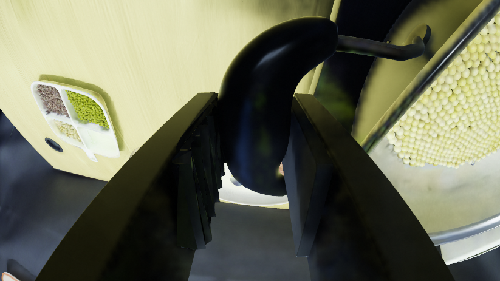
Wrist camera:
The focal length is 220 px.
Input: Estimate how far from the lens the white divided dish at (102, 136) is. Use m.
Output: around 0.329 meters
Input: Estimate the sideways and vertical offset of the white divided dish at (102, 136) from the gripper's line of sight. Use m.
Output: left by 0.269 meters / down by 0.104 meters
